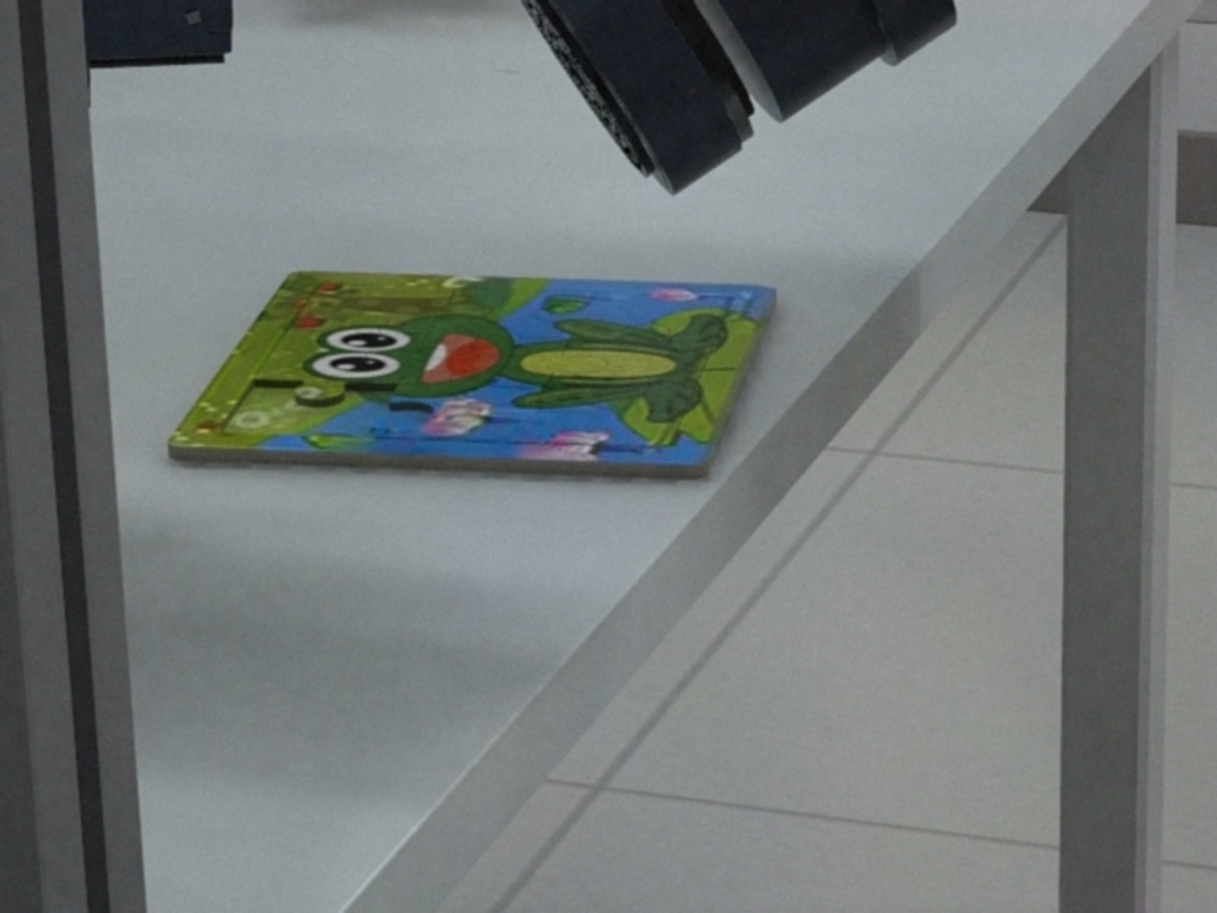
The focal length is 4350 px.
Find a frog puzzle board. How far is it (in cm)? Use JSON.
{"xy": [297, 436], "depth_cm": 118.7}
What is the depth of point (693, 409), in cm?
119.8
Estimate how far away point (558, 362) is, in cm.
123.6
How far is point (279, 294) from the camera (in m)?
1.299
